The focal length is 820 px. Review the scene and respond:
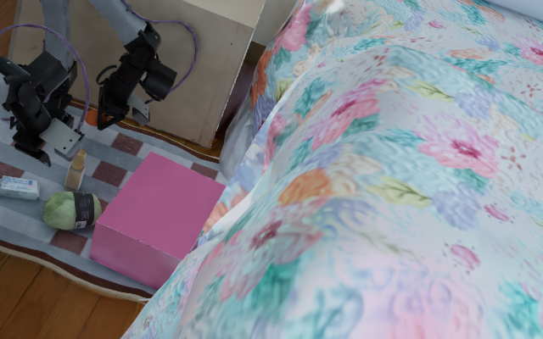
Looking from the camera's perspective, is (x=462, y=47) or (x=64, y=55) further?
(x=64, y=55)

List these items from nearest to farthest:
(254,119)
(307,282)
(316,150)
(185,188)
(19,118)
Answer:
(307,282), (316,150), (19,118), (185,188), (254,119)

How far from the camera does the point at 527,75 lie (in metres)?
1.663

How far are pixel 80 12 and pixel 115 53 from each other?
133 mm

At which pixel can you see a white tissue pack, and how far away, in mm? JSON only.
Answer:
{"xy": [32, 191], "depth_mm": 1833}

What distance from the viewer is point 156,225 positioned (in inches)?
68.78

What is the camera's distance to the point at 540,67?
1721mm

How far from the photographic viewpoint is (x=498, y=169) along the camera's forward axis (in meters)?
1.046

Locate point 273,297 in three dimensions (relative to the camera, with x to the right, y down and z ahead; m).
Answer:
(0.002, 0.123, 0.794)

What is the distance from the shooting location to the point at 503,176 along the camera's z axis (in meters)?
1.039

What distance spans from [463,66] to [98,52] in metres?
0.942

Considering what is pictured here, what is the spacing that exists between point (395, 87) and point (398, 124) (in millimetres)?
88

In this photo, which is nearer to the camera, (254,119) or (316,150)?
(316,150)

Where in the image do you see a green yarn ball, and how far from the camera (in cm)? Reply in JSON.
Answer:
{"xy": [57, 216], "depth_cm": 175.8}

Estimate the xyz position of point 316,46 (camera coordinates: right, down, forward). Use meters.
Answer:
(0.108, -0.293, 1.960)

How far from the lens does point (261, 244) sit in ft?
2.850

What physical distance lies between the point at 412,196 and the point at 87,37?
136.3 cm

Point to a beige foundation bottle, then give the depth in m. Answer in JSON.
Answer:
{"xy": [75, 179], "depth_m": 1.881}

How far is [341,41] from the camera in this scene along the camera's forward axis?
1.591 metres

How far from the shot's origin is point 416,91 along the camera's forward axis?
1103mm
